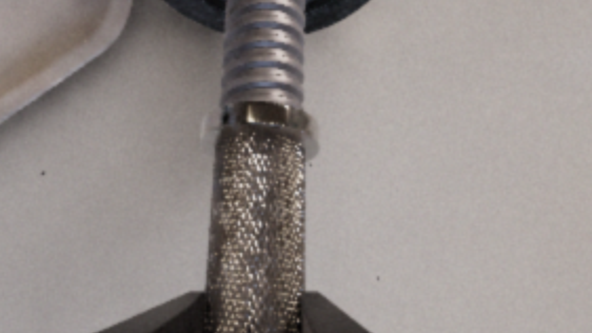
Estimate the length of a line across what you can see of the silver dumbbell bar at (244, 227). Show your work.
Real size ~ 2.4 cm
Edge pixels: (210, 226), (305, 229)
Size in pixels = sqrt((305 - 210)**2 + (229 - 226)**2) = 95 px
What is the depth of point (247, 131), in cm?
12.9
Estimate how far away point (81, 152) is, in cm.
19.1
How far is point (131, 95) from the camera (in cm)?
19.6
